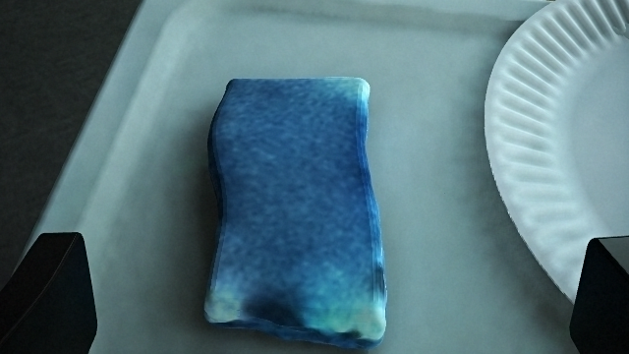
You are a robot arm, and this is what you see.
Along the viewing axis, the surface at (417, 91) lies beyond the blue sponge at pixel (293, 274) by 80mm.
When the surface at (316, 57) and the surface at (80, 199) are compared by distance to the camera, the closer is the surface at (80, 199).
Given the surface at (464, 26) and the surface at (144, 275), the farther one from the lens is the surface at (464, 26).
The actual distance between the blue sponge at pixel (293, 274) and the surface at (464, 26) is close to 172mm.
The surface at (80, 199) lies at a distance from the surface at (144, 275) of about 43mm.
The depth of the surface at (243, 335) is 224mm.
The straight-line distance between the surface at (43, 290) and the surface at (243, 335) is 138mm.
